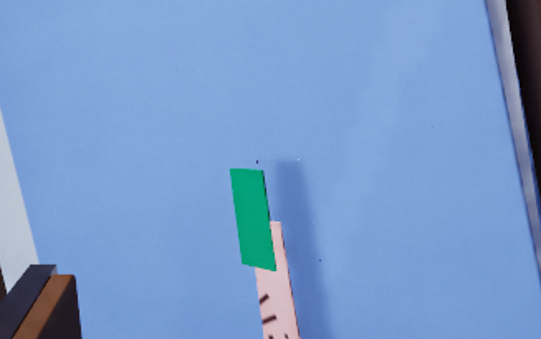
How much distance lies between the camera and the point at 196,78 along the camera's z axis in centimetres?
20.8

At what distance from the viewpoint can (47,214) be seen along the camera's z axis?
0.289 meters

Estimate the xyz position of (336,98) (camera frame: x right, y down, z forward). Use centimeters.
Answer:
(1.4, -1.6, 17.4)

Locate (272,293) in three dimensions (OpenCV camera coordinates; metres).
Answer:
(0.001, 0.031, 0.210)

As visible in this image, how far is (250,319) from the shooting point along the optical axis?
221 millimetres

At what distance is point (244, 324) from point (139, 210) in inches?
1.92

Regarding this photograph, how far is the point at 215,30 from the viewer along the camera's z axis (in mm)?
197

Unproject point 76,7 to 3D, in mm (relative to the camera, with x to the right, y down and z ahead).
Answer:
(-58, -49, 240)

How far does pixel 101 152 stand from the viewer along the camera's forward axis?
0.252 meters

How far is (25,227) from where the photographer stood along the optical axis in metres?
0.303

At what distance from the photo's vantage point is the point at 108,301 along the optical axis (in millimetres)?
275

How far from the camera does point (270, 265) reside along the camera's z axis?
20.7cm

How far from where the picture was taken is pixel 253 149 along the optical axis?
0.200m

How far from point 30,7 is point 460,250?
166 mm
